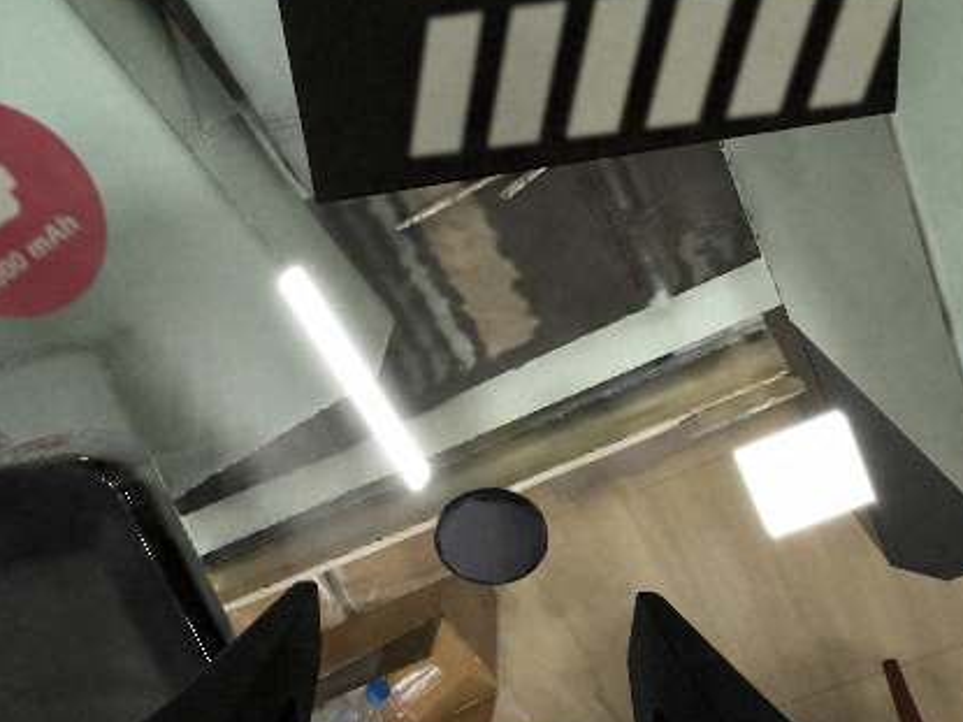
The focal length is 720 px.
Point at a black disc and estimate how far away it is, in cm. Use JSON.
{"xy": [502, 532], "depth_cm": 12.5}
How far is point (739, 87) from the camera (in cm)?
8.0
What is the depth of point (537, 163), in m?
0.08
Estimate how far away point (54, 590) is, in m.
0.12
